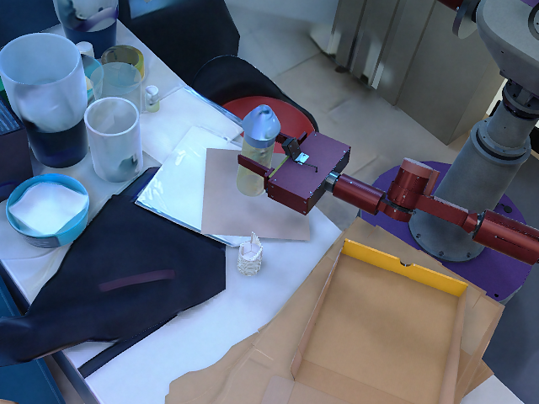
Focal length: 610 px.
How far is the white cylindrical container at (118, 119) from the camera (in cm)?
122.0
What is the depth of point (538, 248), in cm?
98.6
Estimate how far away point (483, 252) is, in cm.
189.6
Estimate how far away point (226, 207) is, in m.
1.23
